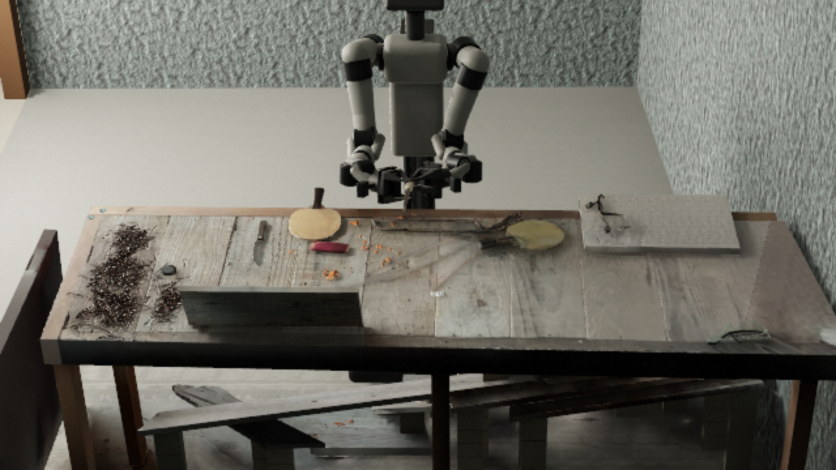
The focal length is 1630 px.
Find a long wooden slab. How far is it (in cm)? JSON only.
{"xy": [178, 419], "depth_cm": 495.5}
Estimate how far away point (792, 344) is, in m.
4.274
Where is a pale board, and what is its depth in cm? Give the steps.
Pixel: (675, 222)
Endpoints: (581, 224), (733, 224)
Size in the image = 733 - 581 = 152 px
True size: about 43.9 cm
Depth = focal length * true size / size in the image = 1630 * 43.9 / 152 = 470.8 cm
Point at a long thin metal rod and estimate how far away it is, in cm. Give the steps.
Pixel: (385, 229)
Endpoints: (376, 228), (522, 221)
Size in the image = sqrt((522 - 376)^2 + (228 - 221)^2) = 146 px
True size: about 42.6 cm
Depth = focal length * true size / size in the image = 1630 * 42.6 / 146 = 475.6 cm
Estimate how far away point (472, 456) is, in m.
5.087
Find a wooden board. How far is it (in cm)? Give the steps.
Pixel: (229, 313)
Endpoints: (182, 306), (361, 306)
Size in the image = 361 - 182 = 179 px
True size: about 47.2 cm
Depth = focal length * true size / size in the image = 1630 * 47.2 / 179 = 429.8 cm
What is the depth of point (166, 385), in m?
5.654
